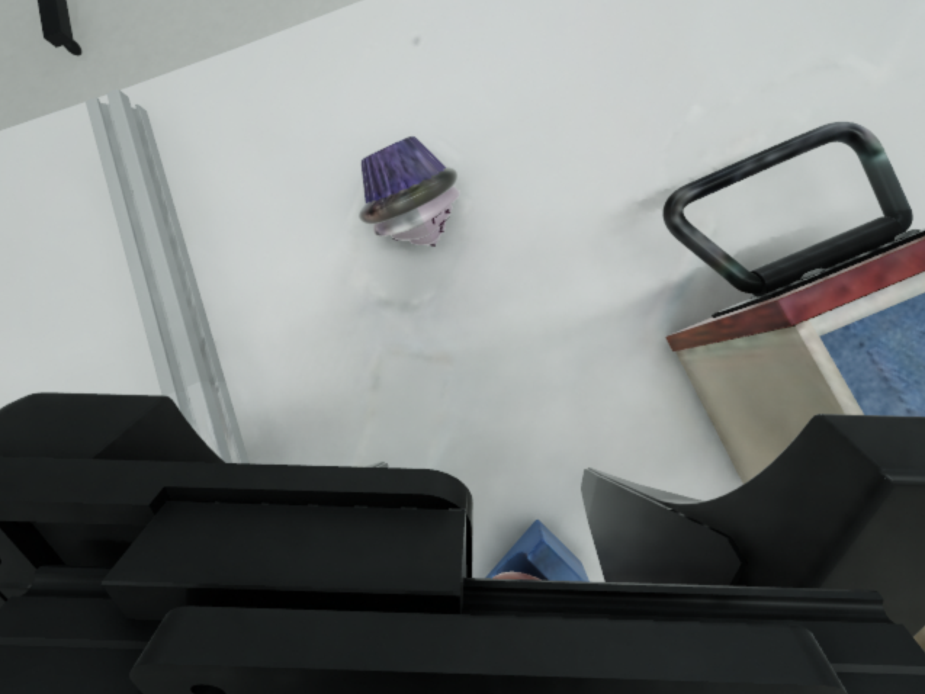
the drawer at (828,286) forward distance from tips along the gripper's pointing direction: 11 mm
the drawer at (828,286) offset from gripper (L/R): right 108 mm
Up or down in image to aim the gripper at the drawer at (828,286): up
